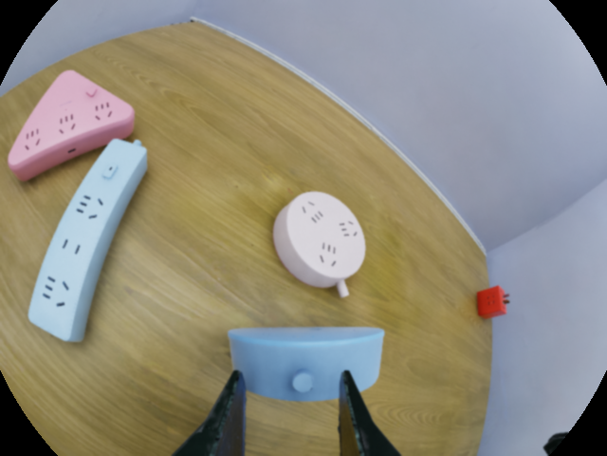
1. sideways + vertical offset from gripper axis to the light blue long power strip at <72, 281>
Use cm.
Left 15.2 cm; up 3.0 cm
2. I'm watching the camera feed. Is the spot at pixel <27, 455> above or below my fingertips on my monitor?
Below
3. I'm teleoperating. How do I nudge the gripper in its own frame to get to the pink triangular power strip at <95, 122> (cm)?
Left 19.7 cm; up 15.2 cm; forward 10.1 cm
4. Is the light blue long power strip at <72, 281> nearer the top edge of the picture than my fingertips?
Yes
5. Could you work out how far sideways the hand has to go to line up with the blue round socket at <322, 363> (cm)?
Right 1.3 cm
